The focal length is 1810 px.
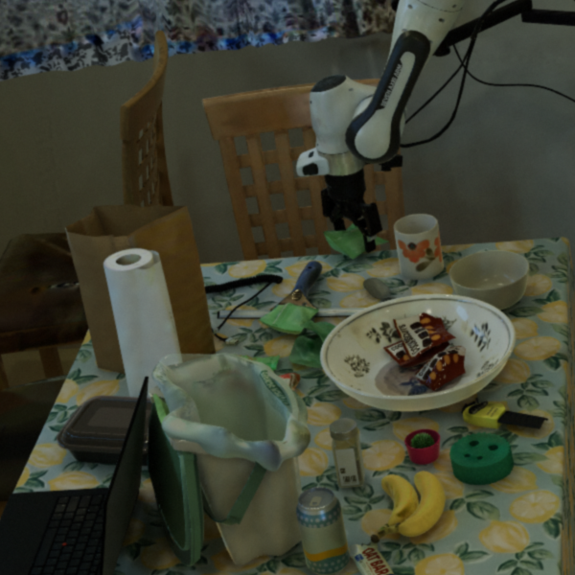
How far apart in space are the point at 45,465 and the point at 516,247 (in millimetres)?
1003

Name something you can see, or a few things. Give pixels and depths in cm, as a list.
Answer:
- green round disc [497, 461]: 277.3 cm
- bin [211, 418]: 281.5 cm
- chair [293, 102]: 381.4 cm
- cream bowl [502, 286]: 330.6 cm
- large white patterned bowl [342, 358]: 311.0 cm

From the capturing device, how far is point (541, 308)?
322.8cm

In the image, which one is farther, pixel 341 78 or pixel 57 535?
pixel 341 78

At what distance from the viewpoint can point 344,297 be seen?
133.08 inches

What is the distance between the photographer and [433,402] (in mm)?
2925

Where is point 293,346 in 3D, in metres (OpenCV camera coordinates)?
(0.011, 0.105, 3.214)

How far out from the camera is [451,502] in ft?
9.07

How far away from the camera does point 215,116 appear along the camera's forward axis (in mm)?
3816

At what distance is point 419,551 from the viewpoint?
267.0cm

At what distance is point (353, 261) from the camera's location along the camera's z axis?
3.50m

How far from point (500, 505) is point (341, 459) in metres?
0.26

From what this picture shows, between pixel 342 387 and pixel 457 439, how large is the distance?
0.21 meters

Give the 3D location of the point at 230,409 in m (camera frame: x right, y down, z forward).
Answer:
(-0.089, 0.191, 2.833)

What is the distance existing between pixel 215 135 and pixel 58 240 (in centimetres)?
75.7

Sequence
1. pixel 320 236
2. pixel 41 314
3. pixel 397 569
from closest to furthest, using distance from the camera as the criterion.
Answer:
pixel 397 569 → pixel 320 236 → pixel 41 314

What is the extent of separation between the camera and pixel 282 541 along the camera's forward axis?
2.70m

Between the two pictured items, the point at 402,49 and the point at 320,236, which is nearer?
the point at 402,49
